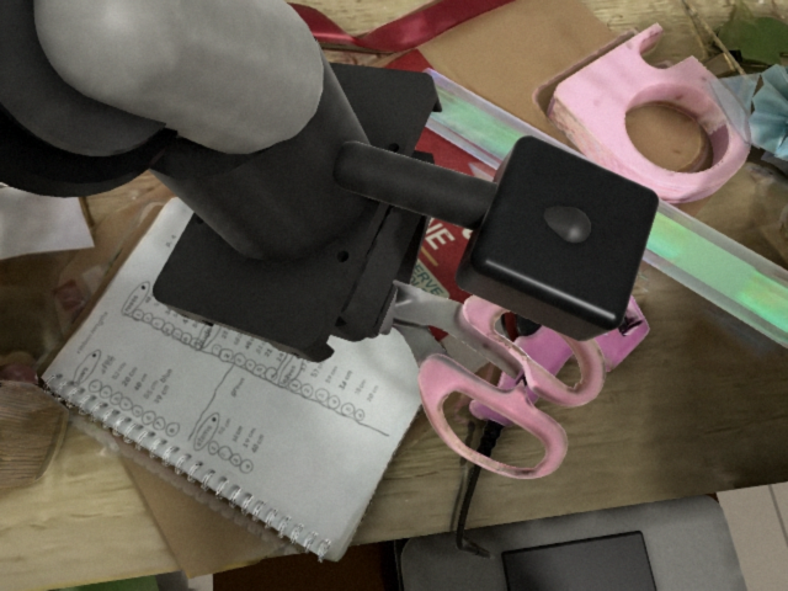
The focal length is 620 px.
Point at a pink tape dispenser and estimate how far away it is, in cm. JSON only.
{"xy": [595, 117], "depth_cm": 40.5}
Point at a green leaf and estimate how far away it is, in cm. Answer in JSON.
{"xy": [759, 49], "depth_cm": 44.2}
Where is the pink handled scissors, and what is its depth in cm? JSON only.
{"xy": [484, 339], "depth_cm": 27.4}
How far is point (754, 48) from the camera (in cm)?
44.1
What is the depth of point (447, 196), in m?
0.161
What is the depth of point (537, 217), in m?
0.155
